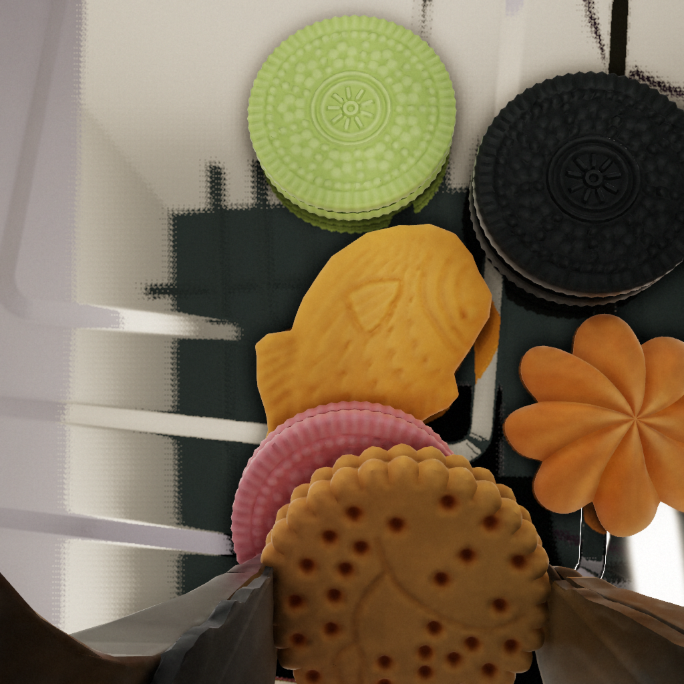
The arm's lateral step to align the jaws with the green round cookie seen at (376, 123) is 0.3 centimeters to the left.
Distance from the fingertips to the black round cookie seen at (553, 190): 7.4 centimeters.
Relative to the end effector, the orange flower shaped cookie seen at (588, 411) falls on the right.
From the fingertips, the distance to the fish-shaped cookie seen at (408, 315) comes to 4.1 centimeters.
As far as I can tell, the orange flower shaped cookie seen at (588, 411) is 13.9 centimeters from the camera.
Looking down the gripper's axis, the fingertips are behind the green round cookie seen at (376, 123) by 6.9 centimeters.
